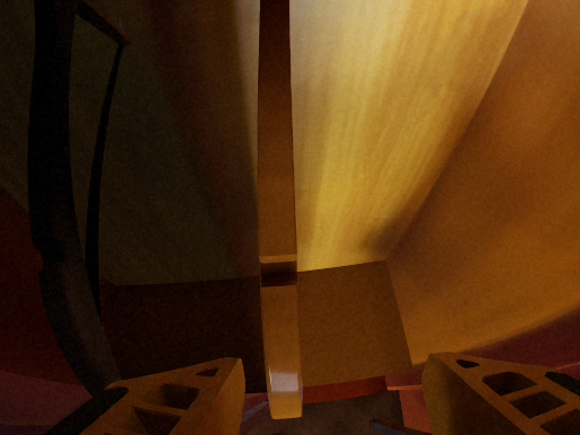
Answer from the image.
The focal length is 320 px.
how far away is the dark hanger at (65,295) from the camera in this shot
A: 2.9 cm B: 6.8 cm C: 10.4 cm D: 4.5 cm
C: 10.4 cm
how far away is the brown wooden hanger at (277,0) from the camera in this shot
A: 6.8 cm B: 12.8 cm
B: 12.8 cm
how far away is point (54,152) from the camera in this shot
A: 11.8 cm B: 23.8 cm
A: 11.8 cm
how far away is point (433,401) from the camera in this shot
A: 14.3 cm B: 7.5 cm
B: 7.5 cm
